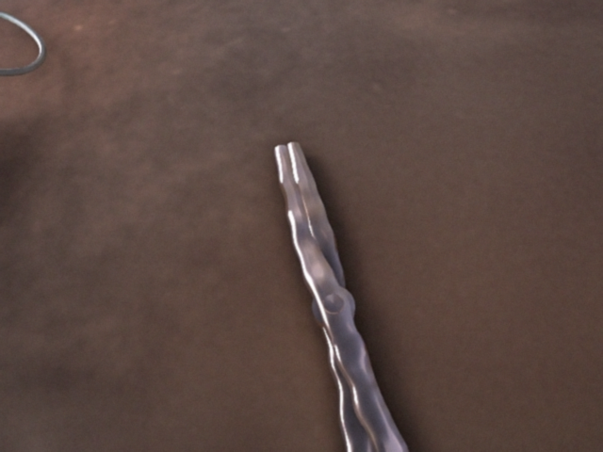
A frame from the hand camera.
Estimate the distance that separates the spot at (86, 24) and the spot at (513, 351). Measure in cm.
32.8cm
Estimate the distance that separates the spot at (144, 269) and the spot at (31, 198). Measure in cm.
8.2cm
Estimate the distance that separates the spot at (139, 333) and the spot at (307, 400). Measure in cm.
7.9cm
